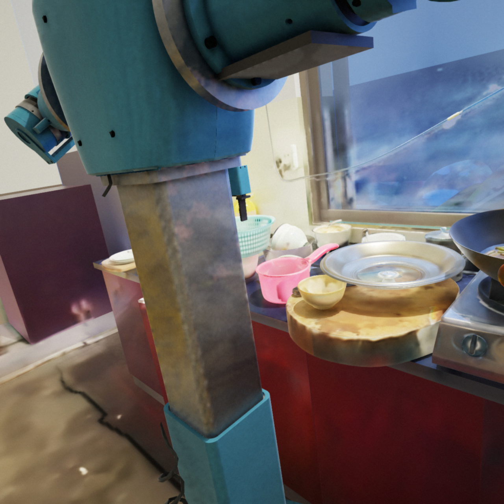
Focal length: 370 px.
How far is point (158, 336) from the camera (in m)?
0.582
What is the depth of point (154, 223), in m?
0.485
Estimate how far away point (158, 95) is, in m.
0.381
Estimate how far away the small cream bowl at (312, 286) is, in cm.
92.1
